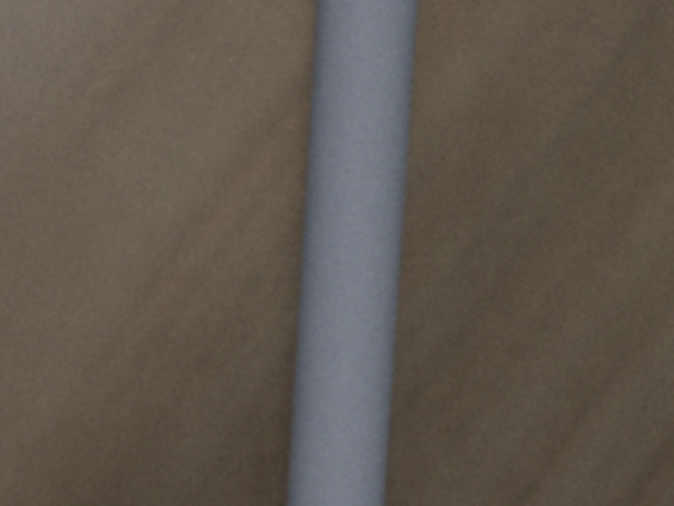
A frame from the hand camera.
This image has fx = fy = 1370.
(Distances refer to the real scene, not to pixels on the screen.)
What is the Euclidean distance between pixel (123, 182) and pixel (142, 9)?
21 millimeters.

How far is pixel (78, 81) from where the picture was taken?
164 millimeters.

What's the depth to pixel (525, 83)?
173 millimeters.

